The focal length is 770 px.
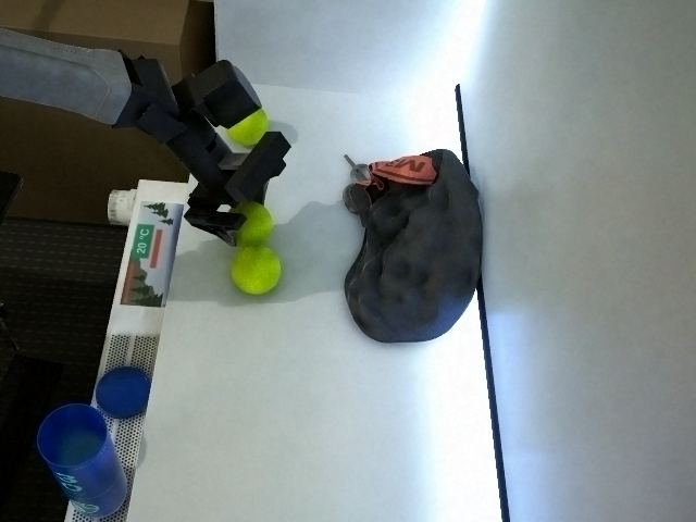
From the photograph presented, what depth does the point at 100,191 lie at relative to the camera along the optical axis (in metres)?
1.880

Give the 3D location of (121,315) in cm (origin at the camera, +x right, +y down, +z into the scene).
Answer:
(-35.0, 8.5, 118.8)

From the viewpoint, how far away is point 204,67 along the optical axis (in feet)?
6.267

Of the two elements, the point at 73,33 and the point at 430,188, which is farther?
the point at 73,33

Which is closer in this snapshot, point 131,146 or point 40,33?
point 40,33

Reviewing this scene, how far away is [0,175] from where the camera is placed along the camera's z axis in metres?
1.154

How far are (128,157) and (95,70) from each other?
3.363 feet

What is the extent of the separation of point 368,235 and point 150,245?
0.406 meters

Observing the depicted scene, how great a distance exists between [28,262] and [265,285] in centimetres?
115.7

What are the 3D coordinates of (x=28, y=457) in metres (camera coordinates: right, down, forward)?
(-0.686, 0.422, 1.656)

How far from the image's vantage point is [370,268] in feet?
3.430

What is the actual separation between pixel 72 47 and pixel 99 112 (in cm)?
6.9

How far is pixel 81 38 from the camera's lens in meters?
1.500

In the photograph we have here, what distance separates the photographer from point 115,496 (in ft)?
3.204

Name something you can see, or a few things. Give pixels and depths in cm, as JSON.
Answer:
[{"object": "blue tennis ball tube", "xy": [71, 459], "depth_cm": 98.4}]

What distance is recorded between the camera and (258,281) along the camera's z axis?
99.5cm

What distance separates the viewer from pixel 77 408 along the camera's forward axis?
35.09 inches

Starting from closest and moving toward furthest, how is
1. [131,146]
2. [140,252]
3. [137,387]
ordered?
1. [137,387]
2. [140,252]
3. [131,146]
